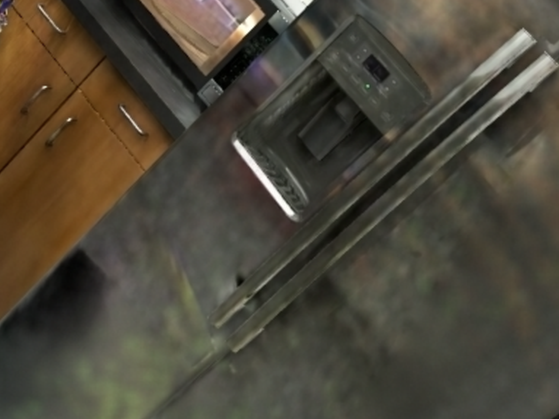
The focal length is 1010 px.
### distance from camera to pixel (x=69, y=336)?
[a] 7.3 ft
[b] 11.1 ft
[a]

### Along the viewing direction, how far away is pixel (x=82, y=365)?
[a] 2.7 ft
[b] 12.1 ft
[c] 4.4 ft
[d] 7.3 ft
[d]

### Does the gap between the lens and pixel (x=243, y=181) exceed 3.1 ft?
[a] No
[b] Yes
[b]

### Estimate how far from the lens pixel (x=383, y=297) is.
[a] 1.6 ft
[b] 6.6 ft
[c] 3.2 ft
[d] 0.8 ft
[b]

